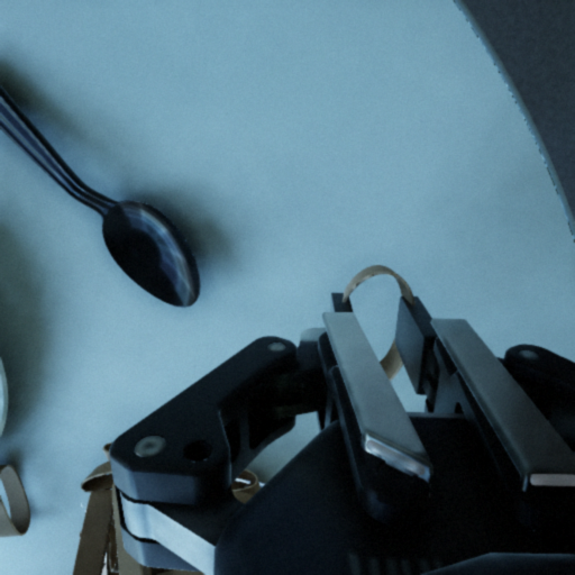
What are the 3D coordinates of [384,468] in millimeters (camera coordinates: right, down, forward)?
(17, 31, 72)

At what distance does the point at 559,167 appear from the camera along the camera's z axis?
1202 millimetres

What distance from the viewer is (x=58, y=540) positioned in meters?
0.282

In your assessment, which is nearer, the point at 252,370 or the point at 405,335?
the point at 252,370

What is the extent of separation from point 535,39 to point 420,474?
4.547ft

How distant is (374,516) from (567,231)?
0.184 m

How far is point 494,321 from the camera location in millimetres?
212

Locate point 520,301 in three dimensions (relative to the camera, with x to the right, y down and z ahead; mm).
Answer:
(116, 7, 208)

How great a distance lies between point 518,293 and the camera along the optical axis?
0.678 ft

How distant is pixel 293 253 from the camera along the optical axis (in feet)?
0.672

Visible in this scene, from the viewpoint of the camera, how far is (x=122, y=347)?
22.8cm

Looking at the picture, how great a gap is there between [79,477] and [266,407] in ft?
0.673

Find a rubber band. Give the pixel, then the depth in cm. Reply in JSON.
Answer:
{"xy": [367, 272], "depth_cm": 15.6}

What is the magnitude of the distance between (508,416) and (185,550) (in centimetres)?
6.6

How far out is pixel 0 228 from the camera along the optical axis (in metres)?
0.207

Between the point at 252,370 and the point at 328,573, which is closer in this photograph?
the point at 328,573

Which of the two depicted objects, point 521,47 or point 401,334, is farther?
point 521,47

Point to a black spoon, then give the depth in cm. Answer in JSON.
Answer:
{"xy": [173, 280], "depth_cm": 20.5}

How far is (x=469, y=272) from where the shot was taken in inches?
8.03
